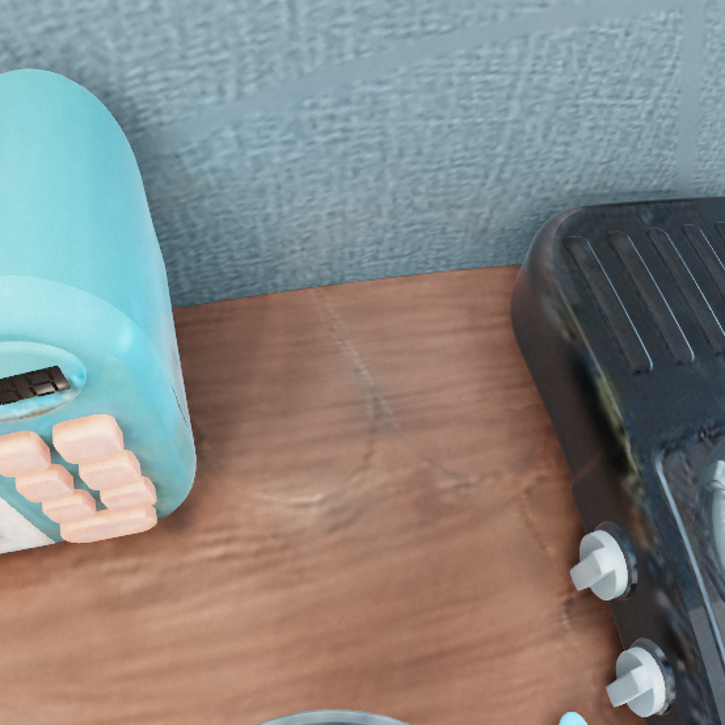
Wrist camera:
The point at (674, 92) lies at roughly 0.254 m from the camera.
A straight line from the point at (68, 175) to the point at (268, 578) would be 0.163 m long.
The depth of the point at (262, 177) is 0.254 m.
